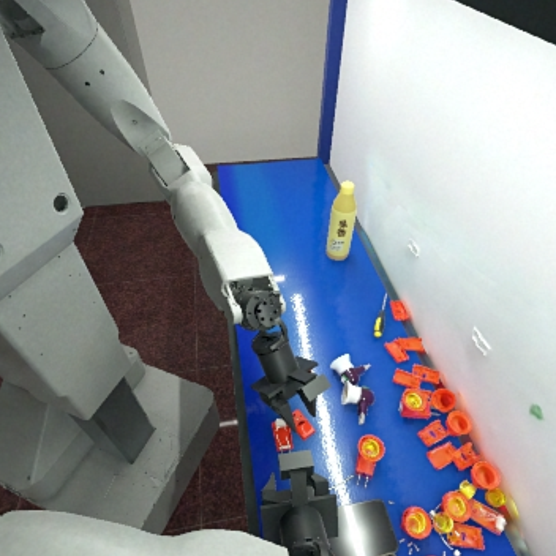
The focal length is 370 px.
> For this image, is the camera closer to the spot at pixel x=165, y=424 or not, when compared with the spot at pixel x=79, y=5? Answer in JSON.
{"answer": false}
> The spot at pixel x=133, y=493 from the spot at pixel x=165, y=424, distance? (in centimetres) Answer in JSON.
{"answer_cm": 21.3}
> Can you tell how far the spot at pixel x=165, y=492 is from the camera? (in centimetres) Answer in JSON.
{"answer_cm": 106.4}
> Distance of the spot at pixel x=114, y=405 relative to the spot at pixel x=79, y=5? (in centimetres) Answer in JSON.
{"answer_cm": 81.3}
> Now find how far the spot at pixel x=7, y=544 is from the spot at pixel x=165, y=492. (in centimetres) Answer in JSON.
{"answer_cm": 87.9}
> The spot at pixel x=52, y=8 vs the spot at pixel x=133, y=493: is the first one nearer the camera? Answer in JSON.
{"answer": true}
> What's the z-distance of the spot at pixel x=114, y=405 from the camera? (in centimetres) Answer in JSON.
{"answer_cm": 94.2}
